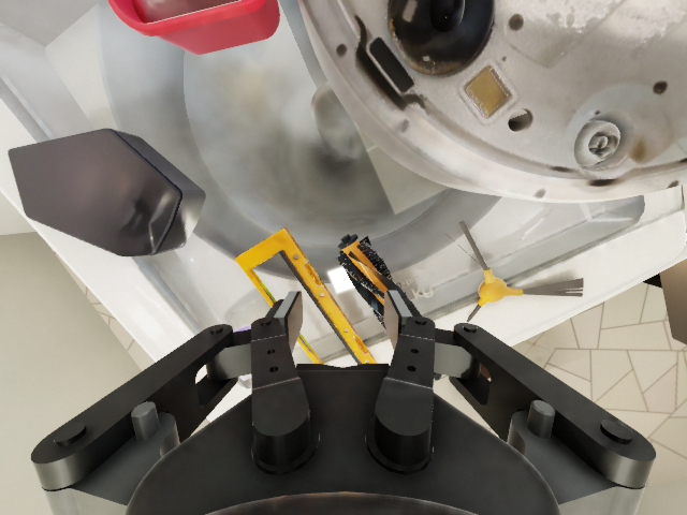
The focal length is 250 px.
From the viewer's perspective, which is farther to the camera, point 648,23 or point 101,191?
point 101,191

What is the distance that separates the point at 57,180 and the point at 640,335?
1933 mm

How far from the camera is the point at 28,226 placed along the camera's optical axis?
119.2 centimetres

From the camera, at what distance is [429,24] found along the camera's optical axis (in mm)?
114

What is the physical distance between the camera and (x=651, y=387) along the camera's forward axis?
1234mm

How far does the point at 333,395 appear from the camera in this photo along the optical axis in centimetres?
7.0

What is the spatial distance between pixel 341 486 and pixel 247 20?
0.232m

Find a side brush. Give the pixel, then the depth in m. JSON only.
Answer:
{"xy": [492, 283], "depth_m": 0.247}

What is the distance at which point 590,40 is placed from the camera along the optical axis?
121 millimetres

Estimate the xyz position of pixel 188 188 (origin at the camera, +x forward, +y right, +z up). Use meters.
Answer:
(0.214, -0.131, 0.058)

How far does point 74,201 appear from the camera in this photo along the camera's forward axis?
8.20 inches

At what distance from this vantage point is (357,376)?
0.256ft

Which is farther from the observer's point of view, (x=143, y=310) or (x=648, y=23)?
(x=143, y=310)

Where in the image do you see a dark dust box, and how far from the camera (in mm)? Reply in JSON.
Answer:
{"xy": [104, 175], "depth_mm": 202}

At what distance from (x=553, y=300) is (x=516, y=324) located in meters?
0.042

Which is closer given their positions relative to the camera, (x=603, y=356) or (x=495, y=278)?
(x=495, y=278)

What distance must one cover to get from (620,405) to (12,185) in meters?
2.145

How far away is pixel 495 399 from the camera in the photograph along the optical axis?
83mm

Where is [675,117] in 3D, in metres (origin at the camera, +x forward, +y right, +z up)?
(0.130, 0.171, 0.072)
